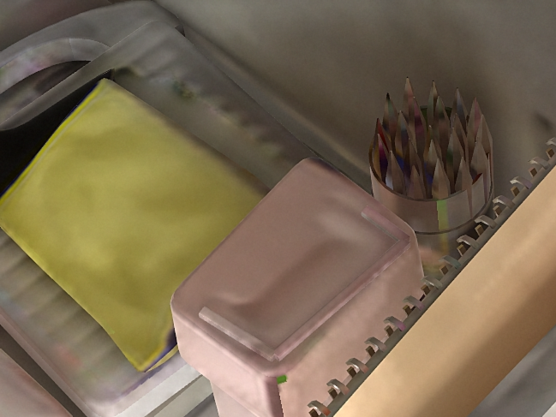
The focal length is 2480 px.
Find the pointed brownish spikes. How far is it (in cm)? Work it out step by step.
Position in the image: (415, 163)
Edge pixels: (376, 123), (493, 163)
Span in pixels = sqrt((493 - 376)**2 + (163 - 123)**2) = 124 px
Real span ~ 4.6 cm
Depth = focal length * real span / span in pixels = 2480 * 4.6 / 124 = 92.0 cm
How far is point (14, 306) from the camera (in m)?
1.009
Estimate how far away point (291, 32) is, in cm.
101.6
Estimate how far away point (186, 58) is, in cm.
107.3
